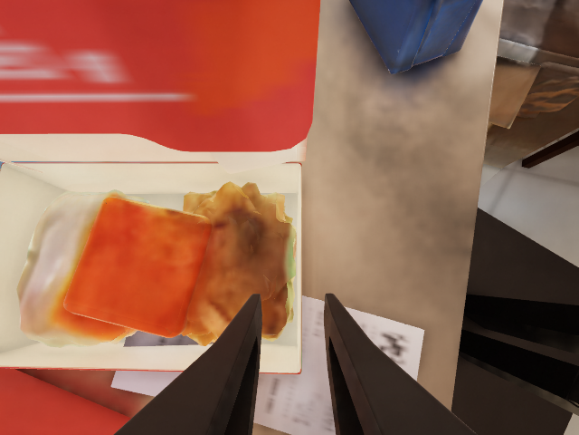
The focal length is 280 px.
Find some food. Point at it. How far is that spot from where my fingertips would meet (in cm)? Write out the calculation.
Where the fingertips would meet: pixel (292, 305), depth ≈ 10.8 cm
Food: pixel (141, 256), depth ≈ 14.7 cm
Forward = object depth - fingertip depth = 14.7 - 10.8 = 3.9 cm
Right of the fingertips ≈ -7.8 cm
Down from the fingertips ≈ -1.4 cm
Straight-line distance = sqrt(forward^2 + right^2 + down^2) = sqrt(3.9^2 + (-7.8)^2 + (-1.4)^2) = 8.8 cm
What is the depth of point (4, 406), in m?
0.15
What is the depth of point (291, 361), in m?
0.14
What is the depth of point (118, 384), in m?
0.17
